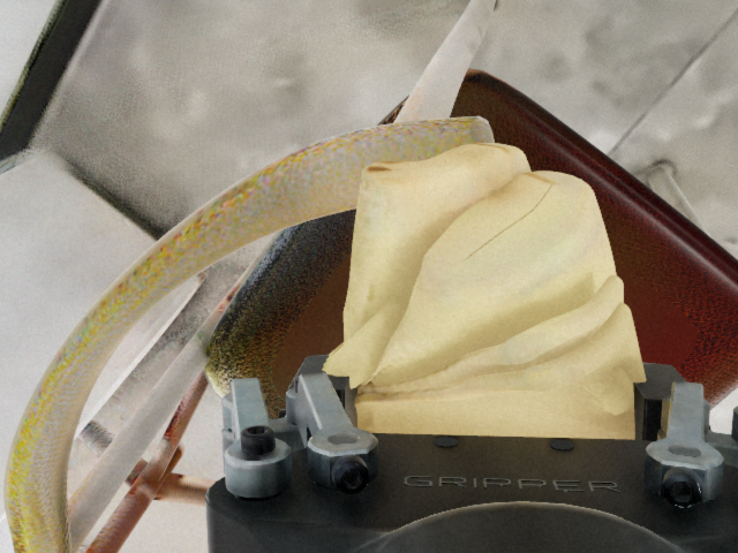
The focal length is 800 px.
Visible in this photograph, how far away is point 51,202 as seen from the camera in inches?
40.14

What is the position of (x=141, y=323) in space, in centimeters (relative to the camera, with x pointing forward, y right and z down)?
(97.3, -27.4, 5.6)

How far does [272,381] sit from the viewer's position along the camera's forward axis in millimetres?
686

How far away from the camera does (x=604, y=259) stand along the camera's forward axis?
0.190m

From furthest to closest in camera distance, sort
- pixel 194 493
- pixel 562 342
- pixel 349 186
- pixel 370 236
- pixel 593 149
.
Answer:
pixel 194 493 → pixel 593 149 → pixel 349 186 → pixel 370 236 → pixel 562 342

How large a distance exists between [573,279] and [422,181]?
0.040m

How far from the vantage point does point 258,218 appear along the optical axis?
0.343 m

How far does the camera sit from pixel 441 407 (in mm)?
194

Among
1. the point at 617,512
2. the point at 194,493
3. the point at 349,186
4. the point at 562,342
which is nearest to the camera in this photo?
the point at 617,512

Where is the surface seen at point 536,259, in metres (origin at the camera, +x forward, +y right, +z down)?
(0.163, 0.034, -0.003)

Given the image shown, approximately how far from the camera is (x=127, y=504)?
0.994 metres

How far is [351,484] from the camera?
0.120 meters

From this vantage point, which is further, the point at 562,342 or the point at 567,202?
the point at 567,202

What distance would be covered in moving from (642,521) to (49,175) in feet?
3.474

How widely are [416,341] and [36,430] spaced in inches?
11.50

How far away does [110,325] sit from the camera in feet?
1.199

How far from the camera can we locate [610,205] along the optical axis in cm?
57.8

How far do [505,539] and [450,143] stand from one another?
0.842 feet

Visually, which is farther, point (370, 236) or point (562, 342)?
point (370, 236)

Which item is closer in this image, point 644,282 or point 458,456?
point 458,456

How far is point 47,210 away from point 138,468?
0.358 m

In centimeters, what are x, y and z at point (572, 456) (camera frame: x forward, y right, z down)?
(13.4, 3.4, 3.0)
